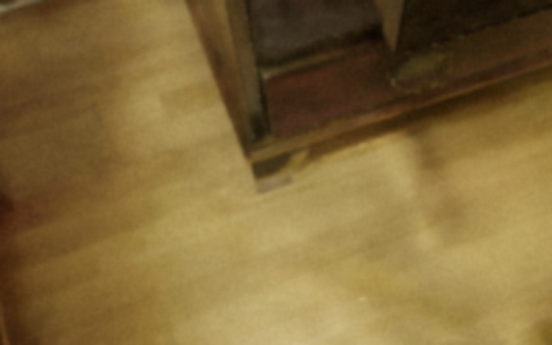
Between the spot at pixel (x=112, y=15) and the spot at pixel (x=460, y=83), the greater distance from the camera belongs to the spot at pixel (x=112, y=15).
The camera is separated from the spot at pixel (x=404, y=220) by 109.8 cm.
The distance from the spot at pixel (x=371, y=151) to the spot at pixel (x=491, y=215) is 24.2 cm.
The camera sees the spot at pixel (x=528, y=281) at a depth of 103.6 cm.
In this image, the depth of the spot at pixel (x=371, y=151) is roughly 115.5 cm.
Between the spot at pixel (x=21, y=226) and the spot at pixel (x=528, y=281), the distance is 83.0 cm.
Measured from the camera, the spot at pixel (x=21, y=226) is 113.6 cm away.
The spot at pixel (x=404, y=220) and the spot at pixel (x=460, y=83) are 24.9 cm apart.
